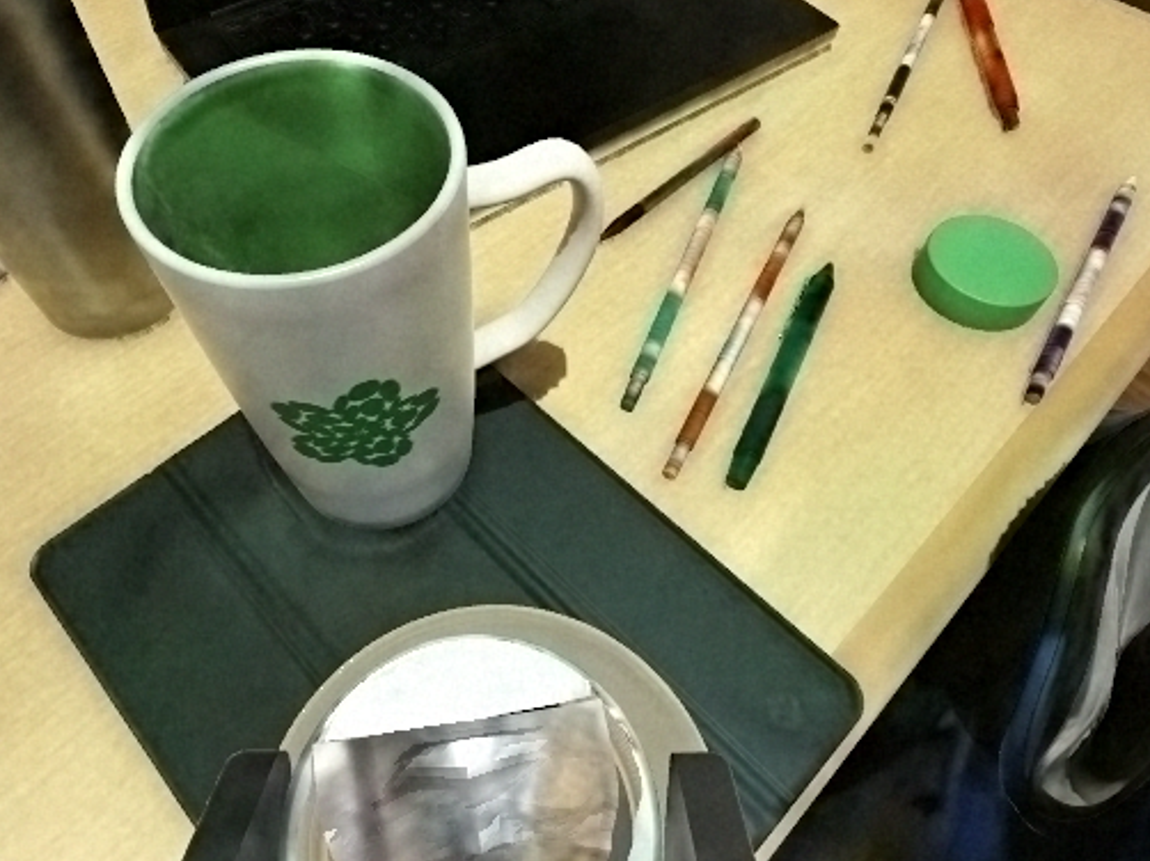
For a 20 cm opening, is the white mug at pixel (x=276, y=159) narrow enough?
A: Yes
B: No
A
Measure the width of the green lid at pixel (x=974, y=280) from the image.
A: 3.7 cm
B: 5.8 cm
B
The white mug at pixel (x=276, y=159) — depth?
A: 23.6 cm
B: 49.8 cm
A
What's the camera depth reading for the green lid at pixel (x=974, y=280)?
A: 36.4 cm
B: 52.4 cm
A
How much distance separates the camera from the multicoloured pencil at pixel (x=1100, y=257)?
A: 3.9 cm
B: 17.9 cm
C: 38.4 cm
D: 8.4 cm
C
